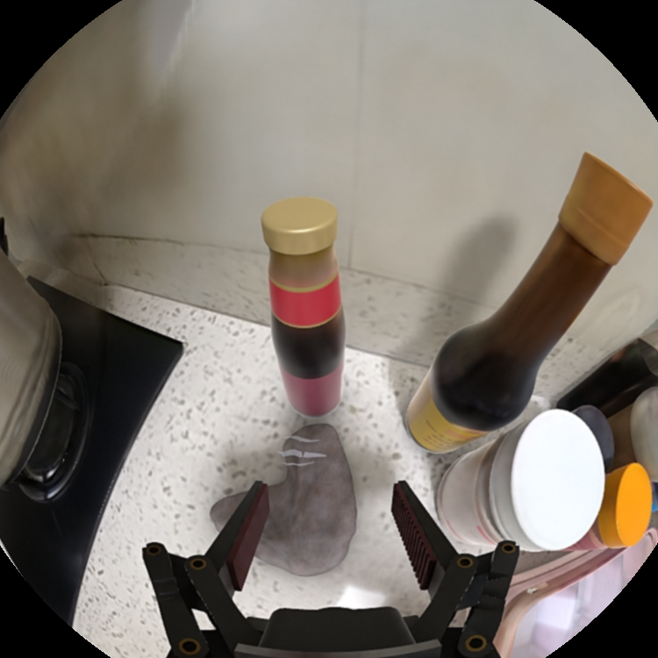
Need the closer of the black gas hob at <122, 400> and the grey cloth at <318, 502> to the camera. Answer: grey cloth
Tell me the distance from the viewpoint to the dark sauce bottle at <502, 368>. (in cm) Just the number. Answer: 11.9
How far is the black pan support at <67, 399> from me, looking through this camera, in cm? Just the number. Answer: 19.6
